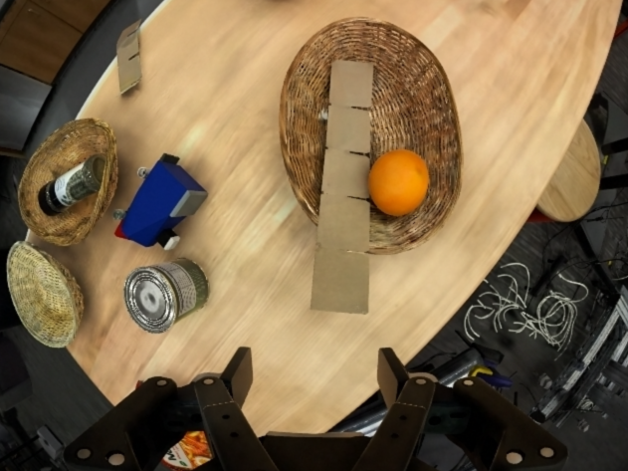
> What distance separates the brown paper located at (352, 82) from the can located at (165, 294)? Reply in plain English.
Just about 278mm.
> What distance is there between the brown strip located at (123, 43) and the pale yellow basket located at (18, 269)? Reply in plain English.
Around 428mm, point to point.
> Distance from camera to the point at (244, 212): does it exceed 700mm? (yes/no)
no
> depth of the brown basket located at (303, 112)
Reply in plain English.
Maybe 263mm.
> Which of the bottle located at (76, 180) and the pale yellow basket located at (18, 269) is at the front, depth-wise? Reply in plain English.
That would be the bottle.
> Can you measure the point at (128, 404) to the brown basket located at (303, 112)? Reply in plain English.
approx 265mm
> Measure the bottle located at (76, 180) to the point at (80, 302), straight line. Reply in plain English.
It comes to 173mm.
